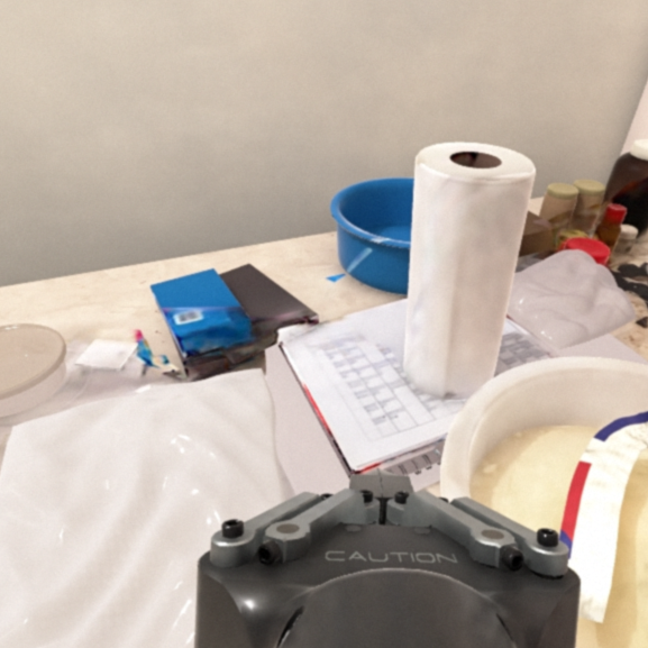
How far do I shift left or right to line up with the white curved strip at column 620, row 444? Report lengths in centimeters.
Right by 16 cm.

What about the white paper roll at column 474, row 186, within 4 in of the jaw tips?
No.

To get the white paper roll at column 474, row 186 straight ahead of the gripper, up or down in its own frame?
Up.

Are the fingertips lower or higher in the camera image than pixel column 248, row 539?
Higher.

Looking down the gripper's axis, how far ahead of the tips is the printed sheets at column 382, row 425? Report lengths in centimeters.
23 cm.

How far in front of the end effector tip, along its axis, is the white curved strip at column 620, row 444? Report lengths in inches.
3 in.

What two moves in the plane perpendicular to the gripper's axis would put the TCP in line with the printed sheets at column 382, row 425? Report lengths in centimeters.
Right by 1 cm, down by 2 cm.

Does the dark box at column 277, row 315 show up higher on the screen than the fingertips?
Yes.

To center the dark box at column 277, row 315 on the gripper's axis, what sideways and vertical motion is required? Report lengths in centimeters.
Left by 11 cm, up by 9 cm.

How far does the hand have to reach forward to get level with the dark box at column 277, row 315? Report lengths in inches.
14 in.

